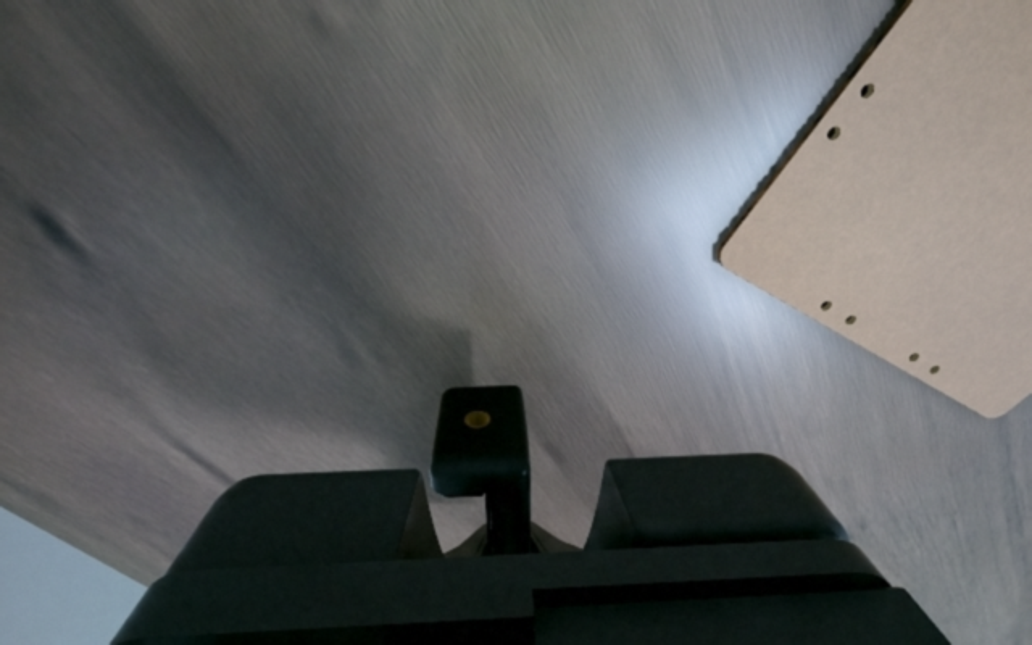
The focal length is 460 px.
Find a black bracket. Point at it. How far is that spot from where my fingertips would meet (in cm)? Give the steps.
Where the fingertips would meet: at (506, 534), depth ≈ 15.0 cm
Black bracket: at (479, 461), depth ≈ 10.9 cm
Ahead = object depth − fingertip depth = 10.9 − 15.0 = -4.1 cm
Right of the fingertips ≈ -0.6 cm
Down from the fingertips ≈ -3.6 cm
Total distance = √(ahead² + right² + down²) = √((-4.1)² + (-0.6)² + (-3.6)²) = 5.5 cm
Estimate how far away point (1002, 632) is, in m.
0.272
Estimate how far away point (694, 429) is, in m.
0.182
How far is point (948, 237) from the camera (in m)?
0.146
